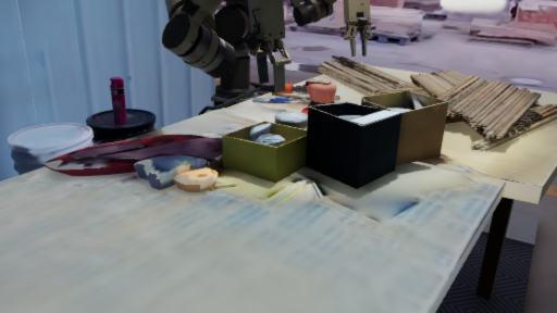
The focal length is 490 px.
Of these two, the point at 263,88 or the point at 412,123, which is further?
the point at 263,88

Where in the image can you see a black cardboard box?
(332, 151)

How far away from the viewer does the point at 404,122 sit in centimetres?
95.6

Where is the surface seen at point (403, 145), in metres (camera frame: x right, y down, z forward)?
(0.249, -0.023, 0.976)

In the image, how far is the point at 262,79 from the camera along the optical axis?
1030 mm

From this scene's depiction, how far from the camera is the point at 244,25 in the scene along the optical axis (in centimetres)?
150.8

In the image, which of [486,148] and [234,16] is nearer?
[486,148]

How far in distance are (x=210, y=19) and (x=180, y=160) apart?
0.307 metres

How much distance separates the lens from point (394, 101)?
1.093 metres

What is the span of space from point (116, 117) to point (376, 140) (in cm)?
173.3

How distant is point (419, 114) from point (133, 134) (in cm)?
164.9

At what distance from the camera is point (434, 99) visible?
40.42 inches

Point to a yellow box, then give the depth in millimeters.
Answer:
(242, 153), 935 millimeters

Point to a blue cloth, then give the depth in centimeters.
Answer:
(156,166), 87.6 centimeters

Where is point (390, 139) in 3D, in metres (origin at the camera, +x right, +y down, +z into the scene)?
(0.212, -0.032, 0.930)

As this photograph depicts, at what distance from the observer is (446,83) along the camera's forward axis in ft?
4.915

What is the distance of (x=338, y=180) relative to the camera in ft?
3.027

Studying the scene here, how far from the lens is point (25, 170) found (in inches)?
81.95

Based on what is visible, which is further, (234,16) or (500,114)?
(234,16)

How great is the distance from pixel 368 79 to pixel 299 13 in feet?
1.434
